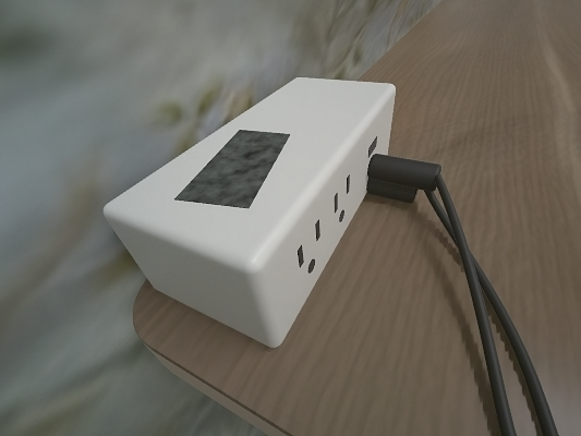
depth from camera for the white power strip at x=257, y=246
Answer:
Approximately 0.074 metres.
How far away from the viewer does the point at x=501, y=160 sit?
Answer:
Approximately 0.168 metres.
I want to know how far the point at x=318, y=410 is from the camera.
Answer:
Approximately 0.085 metres.
